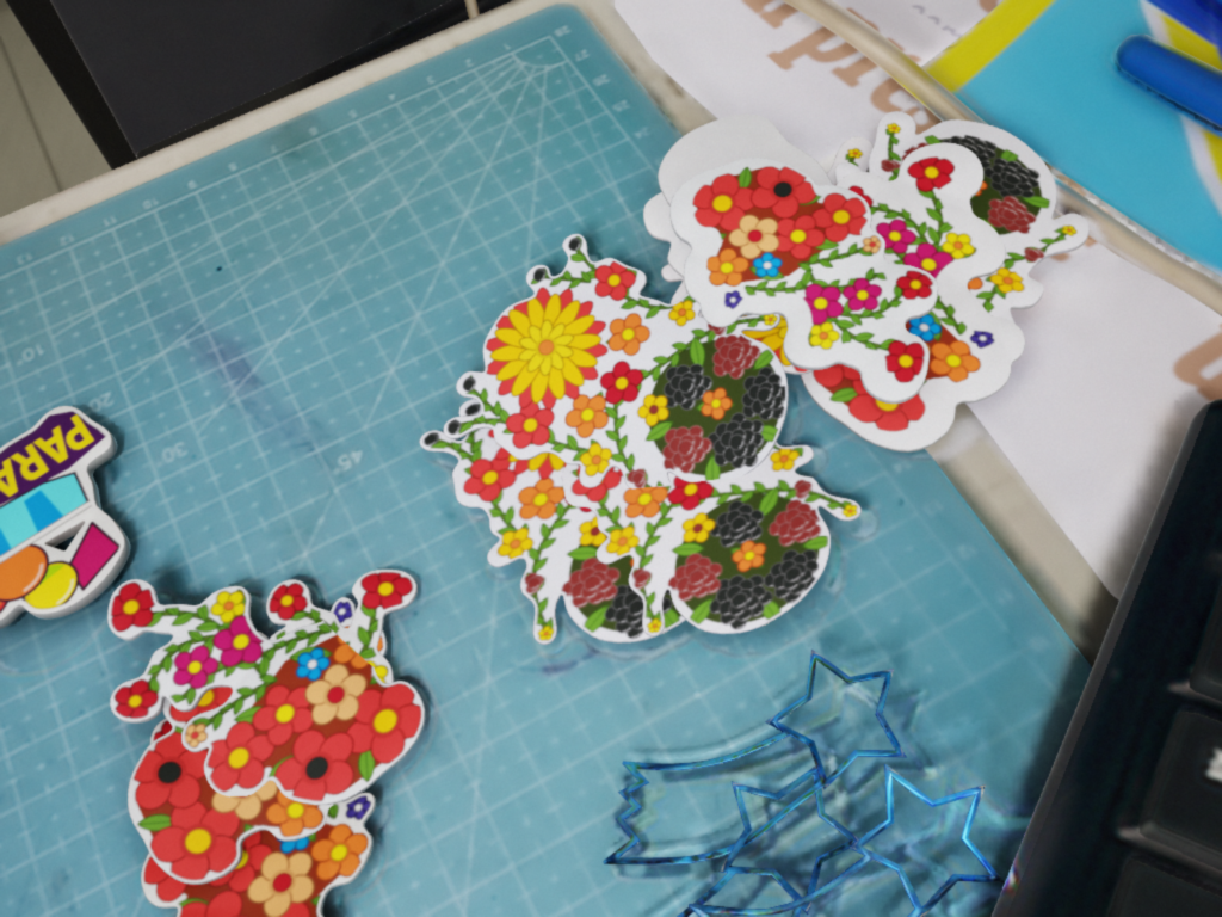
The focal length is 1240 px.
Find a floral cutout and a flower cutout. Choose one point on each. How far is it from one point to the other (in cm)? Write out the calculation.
Floral cutout: at (600, 351), depth ≈ 24.1 cm
Flower cutout: at (203, 837), depth ≈ 20.0 cm
Offset across the image ≈ 10.4 cm
Depth offset = 24.1 - 20.0 = 4.1 cm
Straight-line distance = √(offset across the image² + depth offset²) = √(10.4² + 4.1²) = 11.2 cm
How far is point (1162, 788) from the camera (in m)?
0.174
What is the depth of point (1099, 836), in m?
0.175
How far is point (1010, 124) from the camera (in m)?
0.262
